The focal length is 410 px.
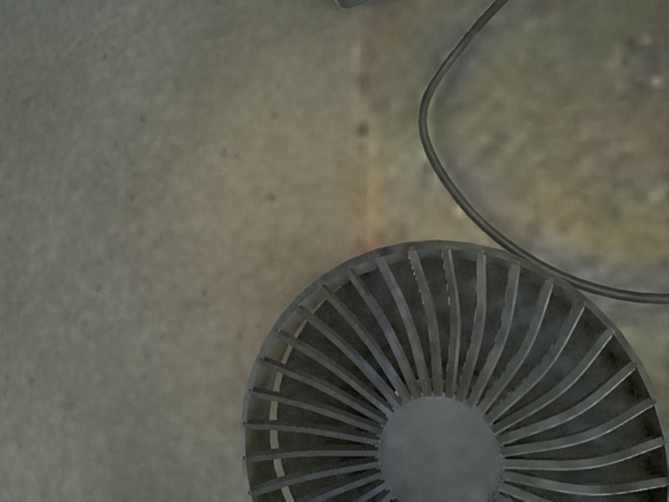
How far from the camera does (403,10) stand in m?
0.313

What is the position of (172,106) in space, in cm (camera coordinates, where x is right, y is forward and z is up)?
(-14.8, 37.5, 13.1)

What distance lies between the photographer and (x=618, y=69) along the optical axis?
0.263 metres

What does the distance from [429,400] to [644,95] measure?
0.759 ft

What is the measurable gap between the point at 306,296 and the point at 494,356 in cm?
9.7

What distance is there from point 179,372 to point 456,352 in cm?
24.6

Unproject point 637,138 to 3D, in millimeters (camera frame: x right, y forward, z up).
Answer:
(188, 256, 70)

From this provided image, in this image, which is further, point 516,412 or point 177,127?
point 177,127

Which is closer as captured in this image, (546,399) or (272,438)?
(546,399)

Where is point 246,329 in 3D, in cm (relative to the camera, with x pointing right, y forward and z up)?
(-7.0, 32.9, -6.2)

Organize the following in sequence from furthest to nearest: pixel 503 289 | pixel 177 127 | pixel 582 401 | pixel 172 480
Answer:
pixel 177 127 > pixel 172 480 > pixel 503 289 > pixel 582 401

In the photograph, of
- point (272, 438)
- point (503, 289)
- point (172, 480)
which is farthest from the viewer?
point (172, 480)

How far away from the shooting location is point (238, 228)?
34.1 cm

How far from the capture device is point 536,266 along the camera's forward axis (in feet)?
0.668

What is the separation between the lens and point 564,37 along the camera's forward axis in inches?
10.82

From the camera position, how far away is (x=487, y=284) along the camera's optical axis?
0.734 ft

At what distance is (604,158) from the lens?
0.261 m

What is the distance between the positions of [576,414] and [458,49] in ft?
0.791

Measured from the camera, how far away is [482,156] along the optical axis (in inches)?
11.19

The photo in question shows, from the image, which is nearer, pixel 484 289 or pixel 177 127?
pixel 484 289

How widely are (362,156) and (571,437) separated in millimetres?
218

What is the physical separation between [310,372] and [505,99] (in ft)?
0.733

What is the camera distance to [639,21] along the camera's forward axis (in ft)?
0.859
